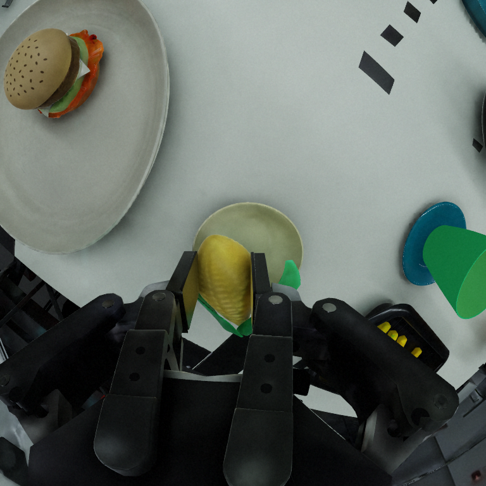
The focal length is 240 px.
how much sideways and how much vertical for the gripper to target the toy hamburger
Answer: 13.0 cm to the left; 12.4 cm up
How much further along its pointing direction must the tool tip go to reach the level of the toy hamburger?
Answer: Approx. 1.9 cm
